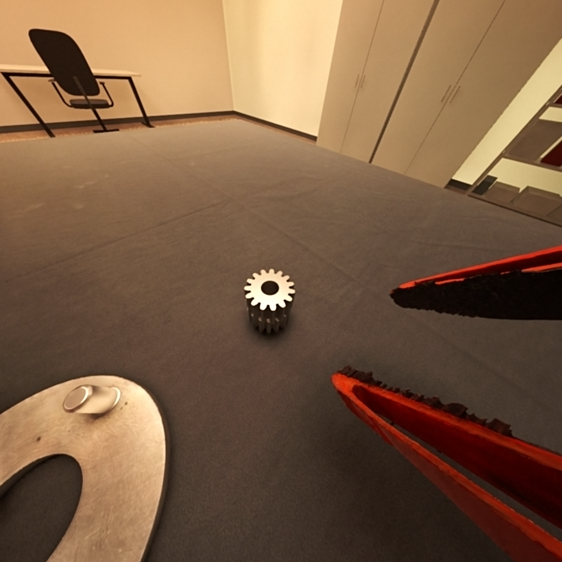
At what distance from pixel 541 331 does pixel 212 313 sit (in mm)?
369

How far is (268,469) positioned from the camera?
11.4 centimetres

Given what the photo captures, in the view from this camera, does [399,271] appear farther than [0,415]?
Yes

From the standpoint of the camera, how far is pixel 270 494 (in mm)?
107

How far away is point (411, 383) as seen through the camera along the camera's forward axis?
151mm

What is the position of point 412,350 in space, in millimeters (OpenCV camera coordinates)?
(132, 69, 170)

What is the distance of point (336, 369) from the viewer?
0.154 m

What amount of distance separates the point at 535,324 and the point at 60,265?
564 mm

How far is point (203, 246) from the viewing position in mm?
241

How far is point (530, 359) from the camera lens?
0.172m

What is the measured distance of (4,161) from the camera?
35.7 centimetres

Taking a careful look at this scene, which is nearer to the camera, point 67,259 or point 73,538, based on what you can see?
point 73,538

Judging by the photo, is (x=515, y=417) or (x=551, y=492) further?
(x=515, y=417)

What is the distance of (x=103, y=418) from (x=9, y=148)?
712 millimetres

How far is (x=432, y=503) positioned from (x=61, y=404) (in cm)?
25.9

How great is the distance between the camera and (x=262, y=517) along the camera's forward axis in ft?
0.333

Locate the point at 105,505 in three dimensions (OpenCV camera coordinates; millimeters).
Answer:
(-98, 126, 95)

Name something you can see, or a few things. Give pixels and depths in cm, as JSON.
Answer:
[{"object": "silver plate", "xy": [102, 427], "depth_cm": 11.5}, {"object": "silver gear", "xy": [270, 298], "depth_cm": 13.5}]
